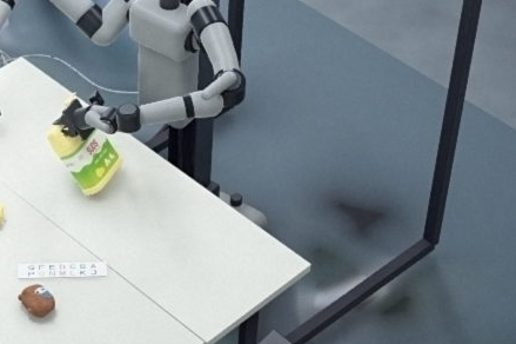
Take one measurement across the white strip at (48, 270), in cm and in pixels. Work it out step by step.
Real span ≈ 23.3 cm
Endpoints: (17, 271), (106, 269)
Span in the image = √((106 - 17)² + (271 - 269)²) = 89 px
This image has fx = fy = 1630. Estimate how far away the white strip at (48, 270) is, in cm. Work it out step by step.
Depth = focal length × real span / span in the image = 1630 × 23.3 / 89 = 426.7 cm
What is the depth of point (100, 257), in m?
4.33
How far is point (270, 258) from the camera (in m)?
4.33
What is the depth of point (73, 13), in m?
4.72
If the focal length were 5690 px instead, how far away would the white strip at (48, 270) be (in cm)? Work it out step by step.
Depth = focal length × real span / span in the image = 5690 × 23.3 / 89 = 1489.6 cm
